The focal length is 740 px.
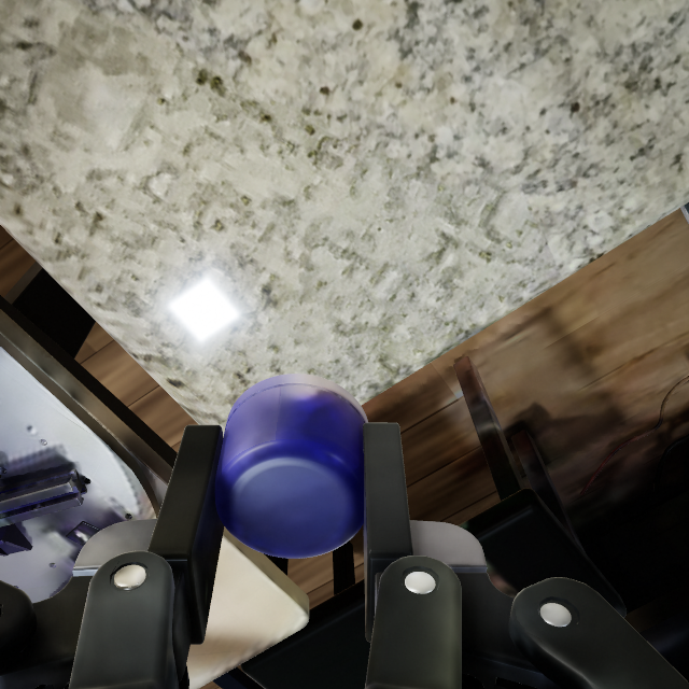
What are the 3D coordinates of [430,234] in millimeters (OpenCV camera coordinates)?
(46, -60, 399)

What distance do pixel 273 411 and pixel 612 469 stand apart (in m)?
1.642

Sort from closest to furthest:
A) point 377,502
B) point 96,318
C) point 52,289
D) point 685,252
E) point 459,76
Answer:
point 377,502
point 459,76
point 96,318
point 52,289
point 685,252

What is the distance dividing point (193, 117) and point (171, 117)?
1.1cm

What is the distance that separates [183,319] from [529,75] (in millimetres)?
224

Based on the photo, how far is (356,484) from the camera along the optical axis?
13.6 centimetres

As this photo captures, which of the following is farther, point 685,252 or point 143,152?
point 685,252

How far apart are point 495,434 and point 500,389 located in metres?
0.311

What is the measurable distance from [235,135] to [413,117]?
0.296 ft

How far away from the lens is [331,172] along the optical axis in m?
0.382

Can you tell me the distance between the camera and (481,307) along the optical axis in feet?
1.381

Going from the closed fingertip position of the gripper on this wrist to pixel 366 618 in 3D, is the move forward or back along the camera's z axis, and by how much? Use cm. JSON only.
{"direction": "back", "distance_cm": 3.0}

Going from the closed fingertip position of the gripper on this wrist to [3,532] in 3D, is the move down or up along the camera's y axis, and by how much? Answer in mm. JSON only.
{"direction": "down", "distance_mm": 108}

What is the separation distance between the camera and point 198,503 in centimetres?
12.6

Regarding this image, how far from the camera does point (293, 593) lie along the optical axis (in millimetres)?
601

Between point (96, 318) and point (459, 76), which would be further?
point (96, 318)

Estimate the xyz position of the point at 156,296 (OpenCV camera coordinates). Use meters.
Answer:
(-0.105, -0.027, 0.411)

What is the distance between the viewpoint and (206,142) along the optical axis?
0.373 meters

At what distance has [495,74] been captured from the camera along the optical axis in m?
0.362

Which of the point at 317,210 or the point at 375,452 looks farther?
the point at 317,210

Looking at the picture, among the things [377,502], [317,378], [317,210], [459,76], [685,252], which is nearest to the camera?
[377,502]

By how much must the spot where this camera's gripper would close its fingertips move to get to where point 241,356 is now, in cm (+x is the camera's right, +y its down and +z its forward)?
(-5.0, -1.7, 27.8)

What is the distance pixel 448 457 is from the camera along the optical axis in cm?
161.0

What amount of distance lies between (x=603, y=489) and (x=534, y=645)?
66.53 inches

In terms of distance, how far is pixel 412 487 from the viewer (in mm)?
1645

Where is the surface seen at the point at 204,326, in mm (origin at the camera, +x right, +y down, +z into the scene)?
(-80, -10, 421)

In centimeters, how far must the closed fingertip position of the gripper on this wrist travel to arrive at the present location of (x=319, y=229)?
25.8
